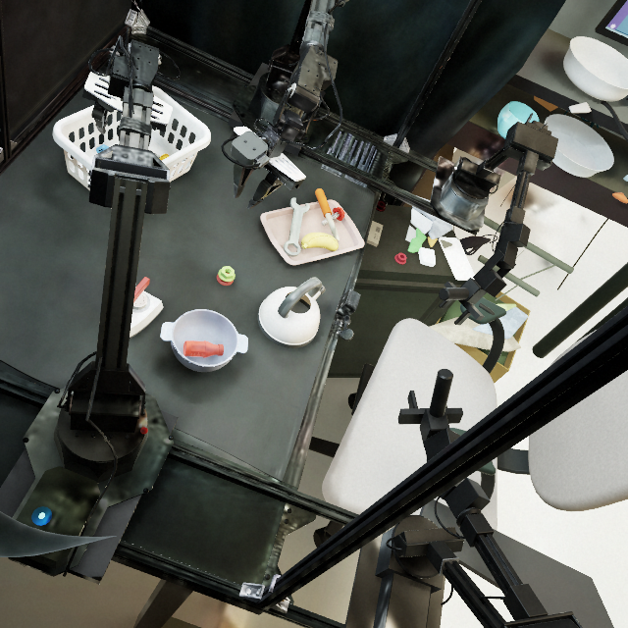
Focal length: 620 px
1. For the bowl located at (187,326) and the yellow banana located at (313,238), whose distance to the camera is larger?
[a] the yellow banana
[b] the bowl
a
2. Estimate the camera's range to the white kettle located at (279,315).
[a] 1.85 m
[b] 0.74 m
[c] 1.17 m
c
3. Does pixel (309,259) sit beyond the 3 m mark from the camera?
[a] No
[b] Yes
a
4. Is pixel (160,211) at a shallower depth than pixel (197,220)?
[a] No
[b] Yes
b
